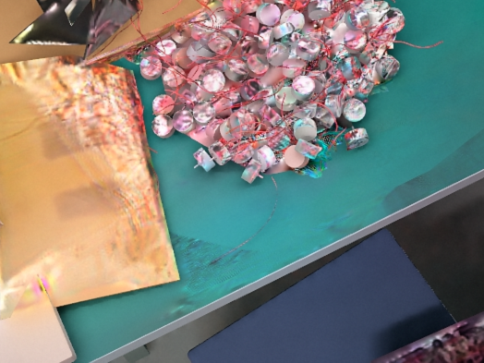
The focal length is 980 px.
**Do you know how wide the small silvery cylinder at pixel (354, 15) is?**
2.7 centimeters.

